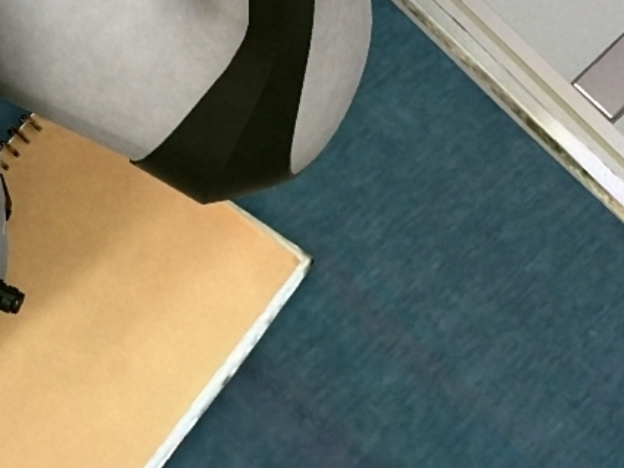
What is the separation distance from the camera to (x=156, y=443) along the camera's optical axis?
0.758 m

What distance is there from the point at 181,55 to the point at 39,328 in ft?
1.010

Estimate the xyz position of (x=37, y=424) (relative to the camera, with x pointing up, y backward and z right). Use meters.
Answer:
(-0.086, -0.753, -0.124)

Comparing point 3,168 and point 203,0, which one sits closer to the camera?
point 203,0

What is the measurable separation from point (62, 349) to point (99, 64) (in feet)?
0.955

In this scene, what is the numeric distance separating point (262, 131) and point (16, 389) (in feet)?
0.987

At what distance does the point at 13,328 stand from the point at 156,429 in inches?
3.18

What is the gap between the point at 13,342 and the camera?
2.507 feet

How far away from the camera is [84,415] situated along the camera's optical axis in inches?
29.81

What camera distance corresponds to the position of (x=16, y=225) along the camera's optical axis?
30.84 inches

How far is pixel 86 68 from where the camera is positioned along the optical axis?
0.502 metres

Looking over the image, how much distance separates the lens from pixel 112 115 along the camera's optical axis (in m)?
0.510

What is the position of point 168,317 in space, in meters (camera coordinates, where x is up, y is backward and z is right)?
(-0.039, -0.779, -0.067)

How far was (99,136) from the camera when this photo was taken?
0.524 meters

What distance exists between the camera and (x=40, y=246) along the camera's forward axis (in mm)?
782

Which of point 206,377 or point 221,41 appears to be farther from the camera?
point 206,377

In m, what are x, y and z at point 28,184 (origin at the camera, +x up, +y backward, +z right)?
(0.024, -0.791, -0.135)

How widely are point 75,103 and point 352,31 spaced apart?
0.087 metres

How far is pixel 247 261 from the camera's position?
2.605 feet

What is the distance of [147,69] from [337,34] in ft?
0.188

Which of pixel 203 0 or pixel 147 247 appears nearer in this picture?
pixel 203 0
